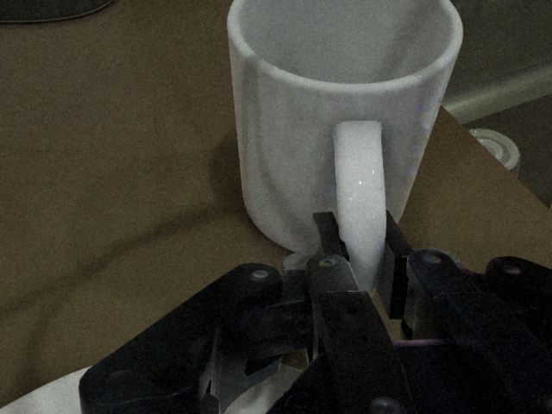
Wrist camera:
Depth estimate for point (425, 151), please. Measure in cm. Around 26.6 centimeters
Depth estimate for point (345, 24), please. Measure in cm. Around 21.1 centimeters
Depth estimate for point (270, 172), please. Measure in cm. Around 18.7 centimeters
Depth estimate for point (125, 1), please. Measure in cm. Around 36.0 centimeters
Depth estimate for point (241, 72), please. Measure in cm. Around 16.3 centimeters
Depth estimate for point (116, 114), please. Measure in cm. Around 28.1 centimeters
